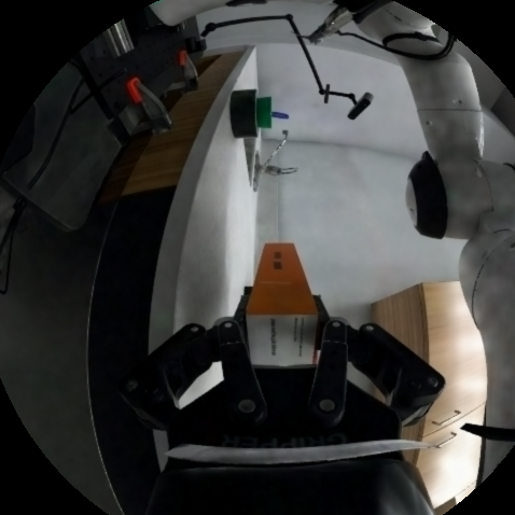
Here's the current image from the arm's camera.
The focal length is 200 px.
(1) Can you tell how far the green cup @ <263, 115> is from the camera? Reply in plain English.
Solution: The green cup @ <263, 115> sits about 32.5 cm away.
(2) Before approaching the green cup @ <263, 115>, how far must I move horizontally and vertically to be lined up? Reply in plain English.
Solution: 2.9 cm left and 27.0 cm up to line up with the green cup @ <263, 115>.
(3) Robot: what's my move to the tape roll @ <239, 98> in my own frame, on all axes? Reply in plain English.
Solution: To get to the tape roll: 7.4 cm left, 30.2 cm up and 24.1 cm forward.
